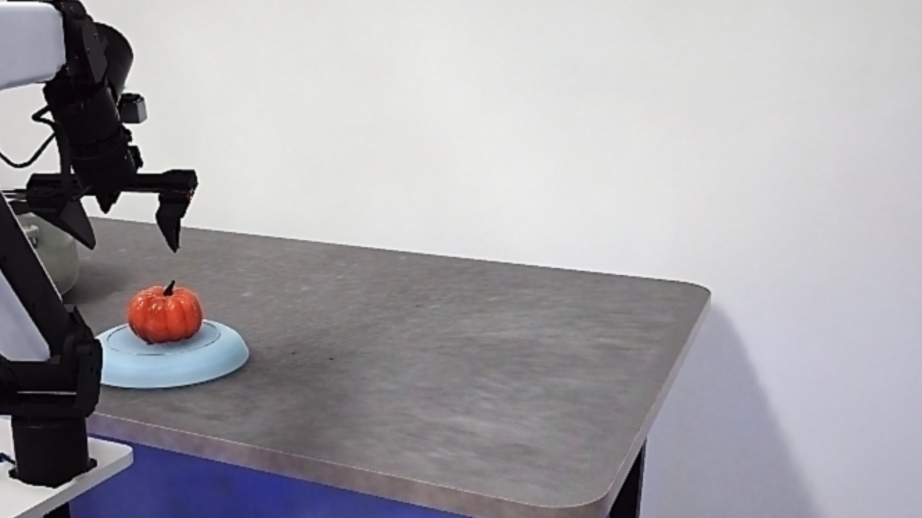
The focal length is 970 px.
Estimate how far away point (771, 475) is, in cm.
150.5
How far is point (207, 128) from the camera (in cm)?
174.5
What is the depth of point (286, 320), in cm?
128.5
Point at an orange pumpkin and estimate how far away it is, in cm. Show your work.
Position in the image: (165, 315)
Edge pixels: (129, 326), (199, 303)
Size in the image = sqrt((199 - 129)^2 + (326 - 303)^2) = 74 px
Physical size ≈ 8.4 cm
Depth = focal length * physical size / size in the image = 970 * 8.4 / 74 = 110.1 cm
